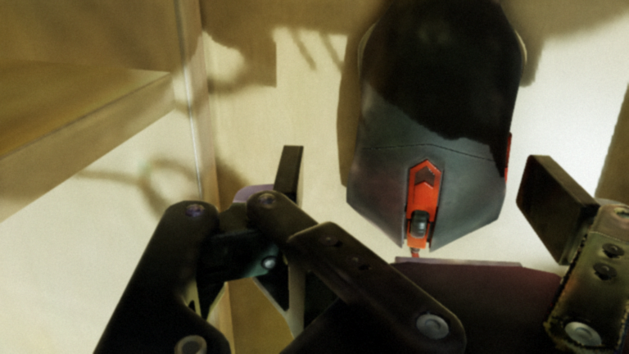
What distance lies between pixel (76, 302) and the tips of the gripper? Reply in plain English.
approx 25.1 centimeters
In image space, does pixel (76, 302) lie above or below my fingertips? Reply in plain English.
In the image, pixel (76, 302) is below the fingertips.
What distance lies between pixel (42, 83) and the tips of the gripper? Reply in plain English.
approx 15.1 centimeters
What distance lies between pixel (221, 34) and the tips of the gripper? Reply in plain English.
approx 10.4 centimeters
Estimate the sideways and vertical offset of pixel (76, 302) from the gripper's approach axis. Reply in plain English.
Move the gripper 20.2 centimeters to the left and 13.9 centimeters down.
